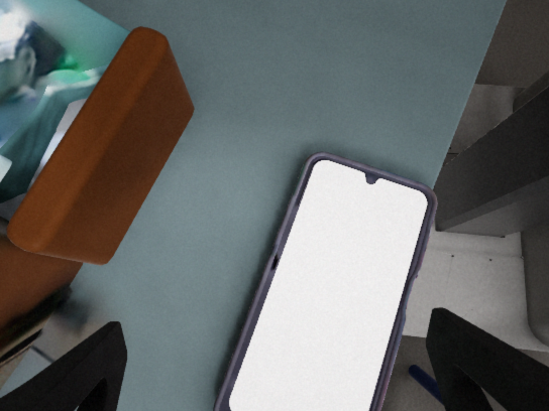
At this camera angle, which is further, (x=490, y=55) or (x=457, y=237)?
(x=490, y=55)

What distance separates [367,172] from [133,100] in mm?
136

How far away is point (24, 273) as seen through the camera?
0.178 m

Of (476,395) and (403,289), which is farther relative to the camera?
(403,289)

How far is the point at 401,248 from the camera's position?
222mm

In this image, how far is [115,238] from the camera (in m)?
0.220

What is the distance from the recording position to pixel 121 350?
109 millimetres

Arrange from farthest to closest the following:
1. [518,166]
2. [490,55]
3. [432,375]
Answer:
1. [490,55]
2. [432,375]
3. [518,166]

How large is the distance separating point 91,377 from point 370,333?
6.11 inches

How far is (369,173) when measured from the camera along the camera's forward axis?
0.231m

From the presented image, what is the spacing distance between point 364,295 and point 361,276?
0.010 m

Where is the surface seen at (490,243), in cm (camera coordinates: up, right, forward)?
(-6.8, 39.0, 73.8)

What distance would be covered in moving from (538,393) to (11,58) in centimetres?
23.2

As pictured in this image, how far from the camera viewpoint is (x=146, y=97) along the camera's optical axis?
0.185 metres

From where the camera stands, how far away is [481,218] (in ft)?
2.024

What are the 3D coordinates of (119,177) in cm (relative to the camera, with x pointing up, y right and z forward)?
(1.4, -8.0, 19.4)

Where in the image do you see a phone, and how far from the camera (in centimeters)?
[357,211], 22.6 centimeters

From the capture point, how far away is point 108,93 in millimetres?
174
